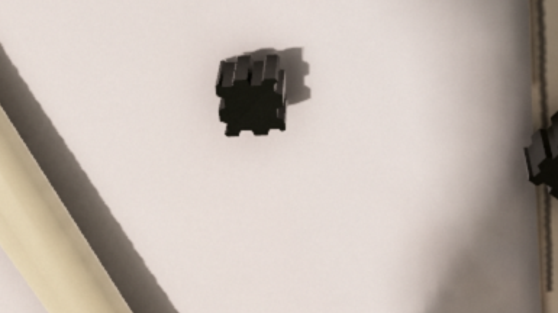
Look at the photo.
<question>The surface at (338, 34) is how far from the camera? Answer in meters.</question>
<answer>~0.102 meters</answer>
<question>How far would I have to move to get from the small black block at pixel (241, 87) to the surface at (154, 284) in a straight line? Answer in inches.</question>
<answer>~1.4 inches</answer>
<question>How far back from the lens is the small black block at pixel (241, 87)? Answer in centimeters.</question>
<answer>~10.0 centimeters</answer>
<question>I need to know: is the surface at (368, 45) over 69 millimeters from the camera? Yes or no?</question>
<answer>Yes</answer>
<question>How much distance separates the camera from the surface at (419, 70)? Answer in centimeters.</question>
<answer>~10.4 centimeters</answer>
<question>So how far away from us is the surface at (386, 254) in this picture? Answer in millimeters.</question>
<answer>~119 millimeters</answer>
